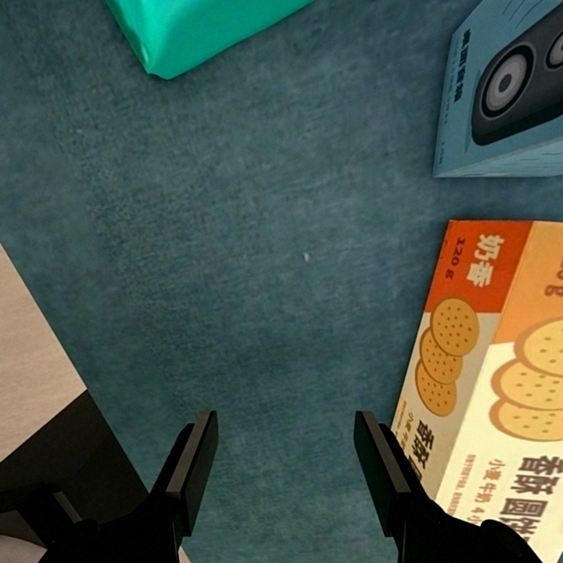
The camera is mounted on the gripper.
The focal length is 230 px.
By how much should the gripper move forward to bring its tips level with the spot at (x=37, y=485)? Answer in a sentence.
For the fingertips to be even with the spot at (x=37, y=485), the arm must advance 5.3 cm.
Please estimate the fingertips' distance from the spot at (x=503, y=268). Answer in a sentence.
From the fingertips, the distance to the spot at (x=503, y=268) comes to 12.9 cm.
Give the along-axis distance from the fingertip plane to the spot at (x=8, y=526). Answer in a sentence.
The gripper's remaining advance to be level with the spot at (x=8, y=526) is 3.5 cm.
left shift needed to align gripper with the spot at (x=37, y=485)?
yes
Is it a move to the right to line the TCP up with the spot at (x=8, y=526)?
no
